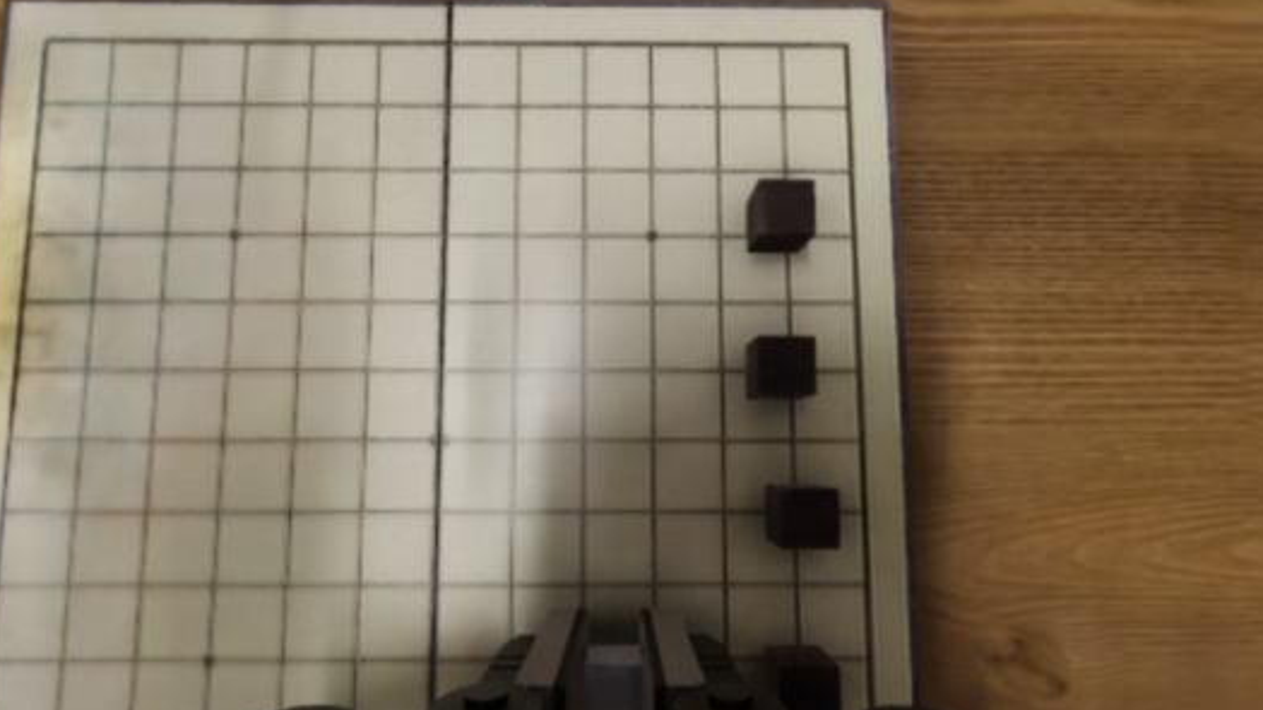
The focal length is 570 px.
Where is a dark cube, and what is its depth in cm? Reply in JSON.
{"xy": [811, 521], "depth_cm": 10.1}
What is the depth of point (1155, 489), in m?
0.129
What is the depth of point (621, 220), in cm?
11.7
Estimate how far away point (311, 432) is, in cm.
11.2
